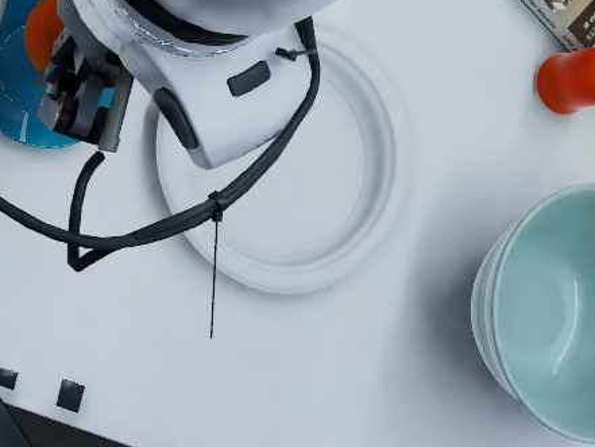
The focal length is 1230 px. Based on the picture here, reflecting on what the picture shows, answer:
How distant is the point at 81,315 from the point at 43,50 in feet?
0.555

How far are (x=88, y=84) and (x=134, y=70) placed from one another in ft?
0.275

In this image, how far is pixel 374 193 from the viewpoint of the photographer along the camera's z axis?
2.713ft

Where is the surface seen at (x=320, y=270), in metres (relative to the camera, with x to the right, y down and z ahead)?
(0.014, 0.030, 0.798)

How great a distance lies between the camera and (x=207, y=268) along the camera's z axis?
2.575 feet

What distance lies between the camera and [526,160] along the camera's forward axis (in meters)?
0.894

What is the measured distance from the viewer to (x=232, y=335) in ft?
2.592

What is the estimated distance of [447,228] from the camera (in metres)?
0.863

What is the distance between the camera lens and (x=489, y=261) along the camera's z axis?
0.812 m

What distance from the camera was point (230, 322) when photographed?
79.0cm

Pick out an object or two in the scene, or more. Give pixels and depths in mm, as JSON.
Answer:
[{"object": "red toy cup", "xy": [579, 88], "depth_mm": 862}, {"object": "light green bowl", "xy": [548, 295], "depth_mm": 881}, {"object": "small printed carton", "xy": [572, 11], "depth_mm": 894}]

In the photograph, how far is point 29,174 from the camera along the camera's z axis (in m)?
0.738

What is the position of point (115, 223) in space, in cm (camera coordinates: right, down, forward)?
(-11.4, 0.0, 76.0)

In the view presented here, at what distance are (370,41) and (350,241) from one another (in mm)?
141
